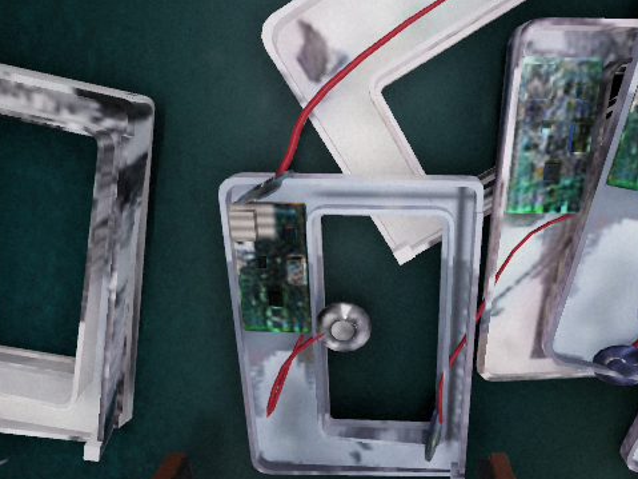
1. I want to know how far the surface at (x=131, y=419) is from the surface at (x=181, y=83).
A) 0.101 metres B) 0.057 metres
A) 0.101 metres
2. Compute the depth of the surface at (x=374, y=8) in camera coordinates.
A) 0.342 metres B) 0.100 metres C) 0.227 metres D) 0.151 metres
B) 0.100 metres
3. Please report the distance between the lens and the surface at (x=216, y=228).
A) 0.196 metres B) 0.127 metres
B) 0.127 metres
